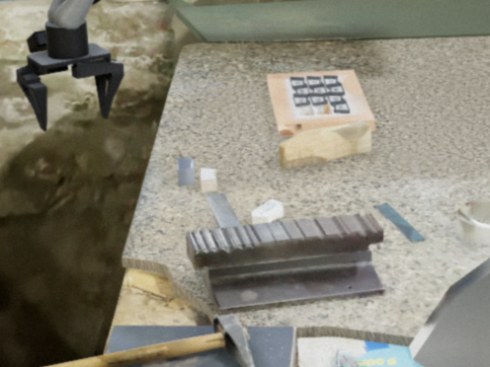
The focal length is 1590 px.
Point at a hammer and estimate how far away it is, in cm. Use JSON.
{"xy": [224, 333], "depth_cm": 165.3}
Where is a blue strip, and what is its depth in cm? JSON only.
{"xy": [398, 224], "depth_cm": 197.8}
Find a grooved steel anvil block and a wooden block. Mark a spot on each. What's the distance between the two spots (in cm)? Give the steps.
Grooved steel anvil block: pixel (338, 263), depth: about 182.3 cm
Wooden block: pixel (325, 141), depth: about 219.6 cm
Offset in the image plane: about 15.8 cm
Depth offset = 219.6 - 182.3 = 37.3 cm
Total distance = sqrt(offset in the image plane^2 + depth offset^2) = sqrt(15.8^2 + 37.3^2) = 40.5 cm
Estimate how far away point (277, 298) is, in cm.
177.6
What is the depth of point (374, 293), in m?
1.786
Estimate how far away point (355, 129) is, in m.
2.214
